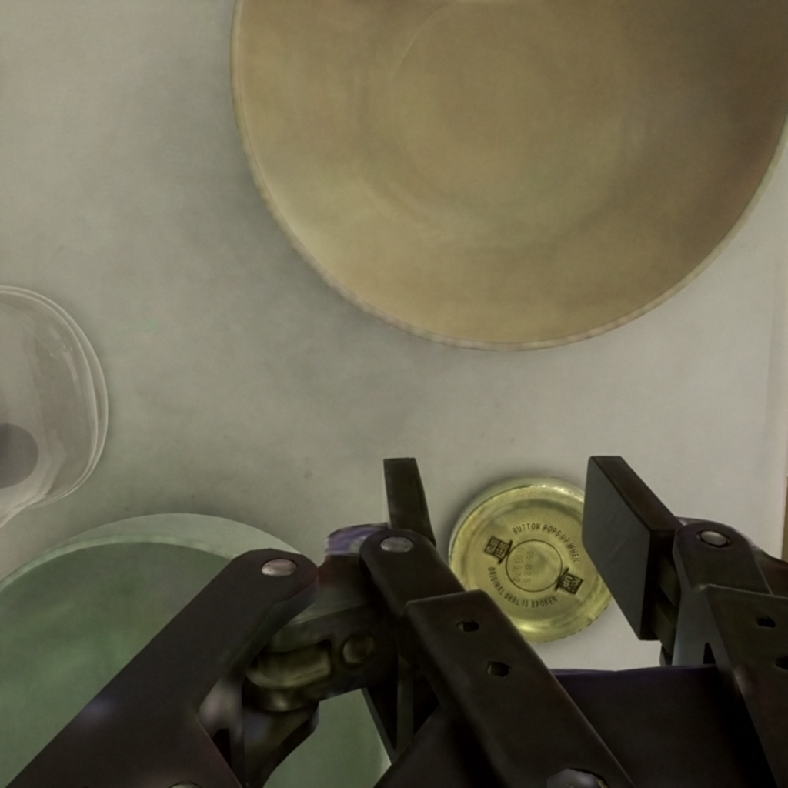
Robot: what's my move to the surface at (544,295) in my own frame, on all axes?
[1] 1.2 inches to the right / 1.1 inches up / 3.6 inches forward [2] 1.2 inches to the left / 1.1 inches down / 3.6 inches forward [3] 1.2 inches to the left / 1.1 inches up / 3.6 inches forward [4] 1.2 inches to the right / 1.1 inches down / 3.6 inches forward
1
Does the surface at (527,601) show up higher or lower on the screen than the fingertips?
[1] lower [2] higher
1
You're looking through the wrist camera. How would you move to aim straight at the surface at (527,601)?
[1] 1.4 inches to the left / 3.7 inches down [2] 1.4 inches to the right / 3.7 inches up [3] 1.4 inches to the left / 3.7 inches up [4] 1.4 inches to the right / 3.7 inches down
4
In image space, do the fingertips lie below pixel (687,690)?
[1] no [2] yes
1
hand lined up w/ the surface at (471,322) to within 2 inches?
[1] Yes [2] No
1
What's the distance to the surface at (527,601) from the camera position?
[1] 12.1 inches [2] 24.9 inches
1
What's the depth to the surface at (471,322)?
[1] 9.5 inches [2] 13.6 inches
1
